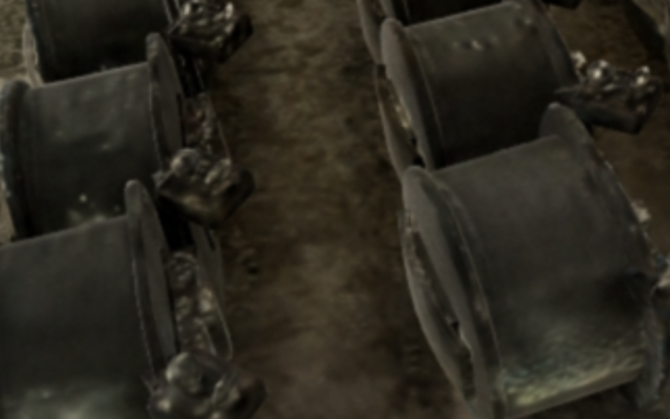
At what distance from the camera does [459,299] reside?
0.13 metres

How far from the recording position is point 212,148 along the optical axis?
0.15 meters

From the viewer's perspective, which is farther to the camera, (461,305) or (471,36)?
(471,36)

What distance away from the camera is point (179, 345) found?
12.8 centimetres

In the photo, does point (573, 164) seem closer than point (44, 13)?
Yes

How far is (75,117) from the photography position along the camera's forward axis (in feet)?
0.49

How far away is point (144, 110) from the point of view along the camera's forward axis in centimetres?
14.8

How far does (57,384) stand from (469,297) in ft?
0.14

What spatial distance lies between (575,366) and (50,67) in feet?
0.27

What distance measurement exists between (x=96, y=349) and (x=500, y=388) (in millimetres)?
42

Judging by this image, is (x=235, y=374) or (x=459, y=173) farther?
(x=459, y=173)

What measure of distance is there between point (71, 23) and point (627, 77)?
76 millimetres

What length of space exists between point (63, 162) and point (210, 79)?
0.04 m

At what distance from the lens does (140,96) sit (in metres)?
0.15

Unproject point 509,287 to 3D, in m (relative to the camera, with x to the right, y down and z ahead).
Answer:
(0.018, 0.008, 0.125)

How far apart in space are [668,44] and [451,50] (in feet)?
0.14

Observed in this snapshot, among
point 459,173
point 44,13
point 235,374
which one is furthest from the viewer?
point 44,13

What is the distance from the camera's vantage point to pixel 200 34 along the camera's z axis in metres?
0.16

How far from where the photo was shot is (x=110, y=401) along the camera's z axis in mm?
122

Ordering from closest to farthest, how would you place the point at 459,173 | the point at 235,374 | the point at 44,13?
the point at 235,374, the point at 459,173, the point at 44,13

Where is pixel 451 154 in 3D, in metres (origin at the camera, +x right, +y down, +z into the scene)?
(0.014, -0.007, 0.148)

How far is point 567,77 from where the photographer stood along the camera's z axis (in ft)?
0.48

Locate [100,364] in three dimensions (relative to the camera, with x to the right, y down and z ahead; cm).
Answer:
(-2.3, 1.5, 12.2)
